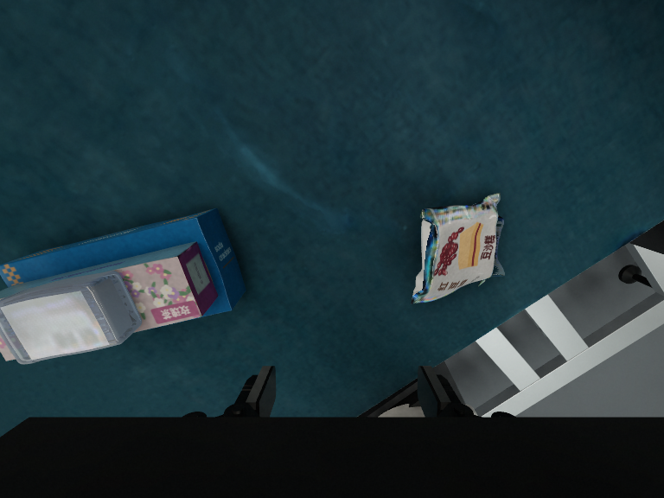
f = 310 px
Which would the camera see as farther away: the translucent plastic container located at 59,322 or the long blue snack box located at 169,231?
the long blue snack box
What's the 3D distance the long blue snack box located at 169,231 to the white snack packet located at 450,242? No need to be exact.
around 27 cm
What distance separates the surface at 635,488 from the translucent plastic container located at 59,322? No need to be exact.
around 32 cm
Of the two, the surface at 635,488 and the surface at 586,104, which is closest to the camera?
the surface at 635,488
